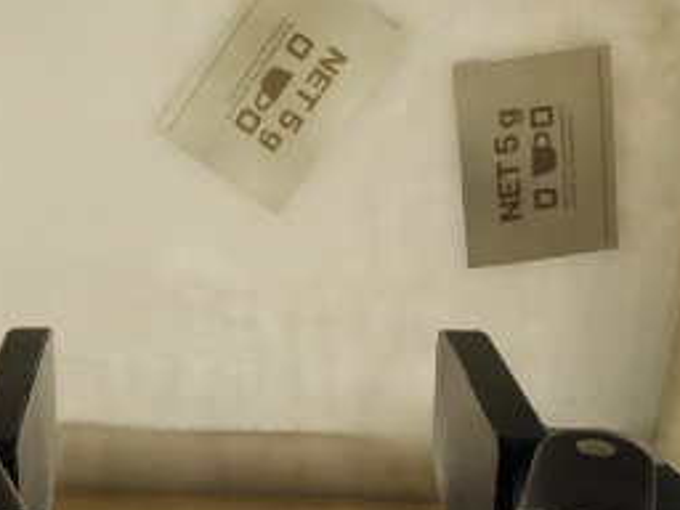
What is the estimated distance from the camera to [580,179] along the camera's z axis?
0.348 meters

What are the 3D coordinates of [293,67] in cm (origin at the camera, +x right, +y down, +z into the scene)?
(-1.4, -5.4, 32.6)

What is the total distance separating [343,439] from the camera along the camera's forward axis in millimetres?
368

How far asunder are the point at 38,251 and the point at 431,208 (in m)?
0.119

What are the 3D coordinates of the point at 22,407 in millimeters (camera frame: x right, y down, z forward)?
(-38, 18, 132)

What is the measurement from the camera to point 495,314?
0.362 meters

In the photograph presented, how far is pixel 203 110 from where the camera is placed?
0.326 metres

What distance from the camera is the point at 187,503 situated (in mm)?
360

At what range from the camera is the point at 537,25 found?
0.336 m

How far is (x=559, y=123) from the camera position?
0.341 metres

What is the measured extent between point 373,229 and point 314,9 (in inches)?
2.72

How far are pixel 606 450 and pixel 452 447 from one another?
0.034m

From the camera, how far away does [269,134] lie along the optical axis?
1.085 ft
